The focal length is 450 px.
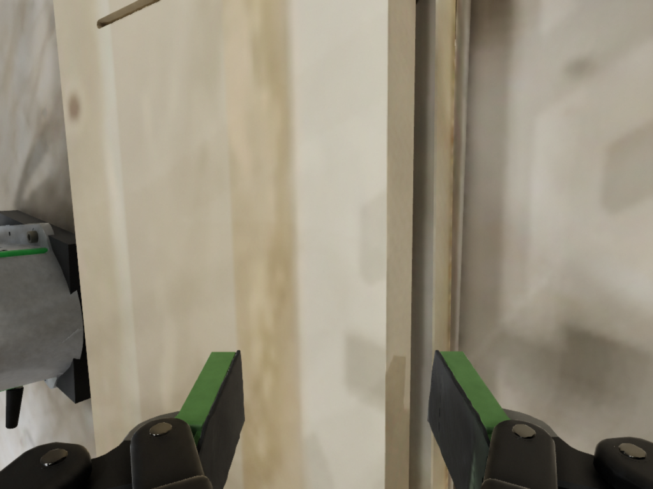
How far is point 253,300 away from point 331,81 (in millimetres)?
98

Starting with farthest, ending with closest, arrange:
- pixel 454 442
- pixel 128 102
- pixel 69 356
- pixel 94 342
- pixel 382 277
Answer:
pixel 69 356 → pixel 94 342 → pixel 128 102 → pixel 382 277 → pixel 454 442

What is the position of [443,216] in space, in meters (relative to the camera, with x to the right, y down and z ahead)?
(0.048, -0.011, 0.184)

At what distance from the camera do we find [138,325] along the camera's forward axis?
0.27 m

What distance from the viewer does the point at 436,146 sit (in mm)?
174

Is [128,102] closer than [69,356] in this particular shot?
Yes

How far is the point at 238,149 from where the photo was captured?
0.628 feet

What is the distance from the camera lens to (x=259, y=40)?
0.18 m

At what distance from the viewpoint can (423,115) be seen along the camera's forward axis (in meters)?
0.17

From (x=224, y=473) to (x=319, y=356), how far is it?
7.1cm

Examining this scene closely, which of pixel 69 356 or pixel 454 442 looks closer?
pixel 454 442

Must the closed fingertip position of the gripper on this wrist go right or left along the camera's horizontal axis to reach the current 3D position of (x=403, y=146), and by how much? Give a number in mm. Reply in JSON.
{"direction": "right", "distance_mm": 24}

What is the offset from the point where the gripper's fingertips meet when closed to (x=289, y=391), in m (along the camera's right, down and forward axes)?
(-0.019, 0.020, 0.048)

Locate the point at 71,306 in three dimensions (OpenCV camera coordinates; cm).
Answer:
(-24.9, 6.1, 43.7)

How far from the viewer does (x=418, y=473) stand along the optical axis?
197mm

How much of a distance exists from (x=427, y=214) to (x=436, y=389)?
7.3 centimetres

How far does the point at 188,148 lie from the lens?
21.3 centimetres

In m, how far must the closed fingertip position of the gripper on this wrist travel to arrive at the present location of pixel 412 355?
0.06

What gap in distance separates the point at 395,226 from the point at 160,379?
177 mm

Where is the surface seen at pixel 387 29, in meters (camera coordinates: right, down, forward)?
(0.019, -0.068, 0.142)

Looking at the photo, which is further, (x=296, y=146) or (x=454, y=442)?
(x=296, y=146)

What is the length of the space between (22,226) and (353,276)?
47.7cm

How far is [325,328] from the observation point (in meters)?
0.17

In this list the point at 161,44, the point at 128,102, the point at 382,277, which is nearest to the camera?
the point at 382,277

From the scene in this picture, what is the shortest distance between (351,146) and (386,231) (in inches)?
1.28

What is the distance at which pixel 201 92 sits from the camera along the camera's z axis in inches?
7.97

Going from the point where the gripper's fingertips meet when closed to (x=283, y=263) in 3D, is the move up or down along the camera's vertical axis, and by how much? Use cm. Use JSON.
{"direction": "up", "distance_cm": 3.5}
